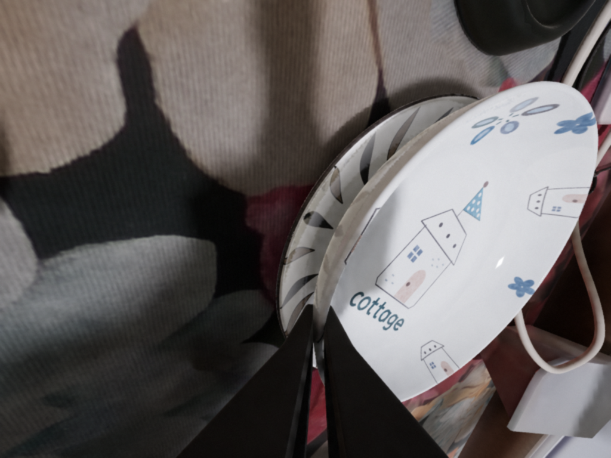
sideways move needed to align with the white power cord at pixel (598, 339)?
Options: 31.4cm to the left | 31.4cm to the right
=> 31.4cm to the right
From the wrist camera's point of view, how high or low is the white power cord at pixel (598, 339) relative to the gripper's aim?
Options: 13.7cm down | 13.7cm up
=> 13.7cm down
Can you tell how far the white power cord at pixel (598, 339) is from the camera?
Options: 12.8cm | 25.2cm
=> 25.2cm
